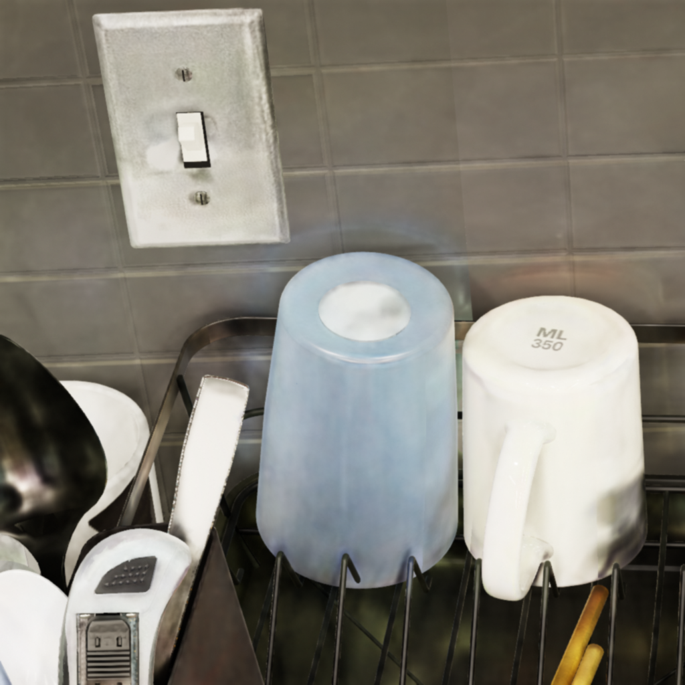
**Question:** Distance, the blue cup near (322, 449) to the black dish rack near (195, 344)?
**Answer:** Around 10.3 centimeters, point to point.

**Question:** Depth of the surface at (83, 65) from the viewer?
**Answer:** It's about 96.0 centimeters away.

**Question:** Estimate the distance between the camera and the blue cup near (322, 449).
**Answer:** It's 93.5 centimeters away.

**Question:** How far off is the surface at (279, 372) from whoever took this picture?
**Answer:** It's roughly 93.7 centimeters from the lens.

**Question:** Determine whether the black dish rack near (195, 344) is positioned at a distance of less than 43 centimeters from the camera. Reply YES or NO.
**Answer:** NO

